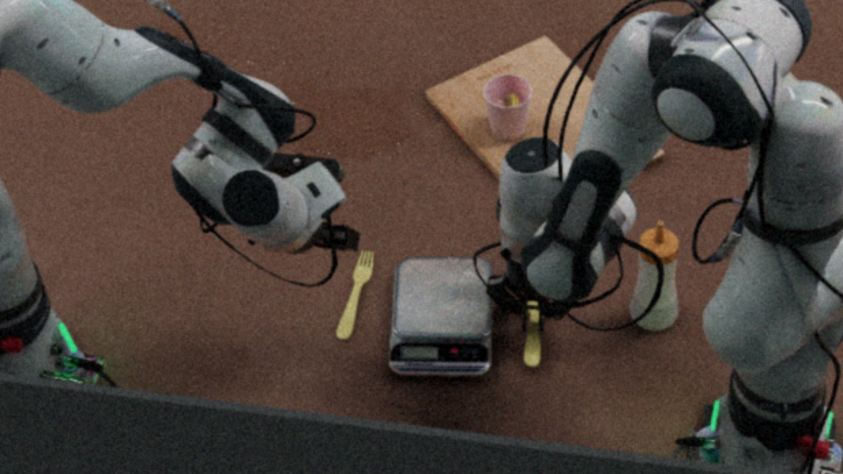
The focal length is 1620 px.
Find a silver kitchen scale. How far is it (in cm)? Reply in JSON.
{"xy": [431, 297], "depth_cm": 234.9}
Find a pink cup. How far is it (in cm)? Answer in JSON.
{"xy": [500, 117], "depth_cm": 254.2}
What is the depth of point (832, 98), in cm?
171.9
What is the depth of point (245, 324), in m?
2.392
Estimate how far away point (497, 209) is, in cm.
226.6
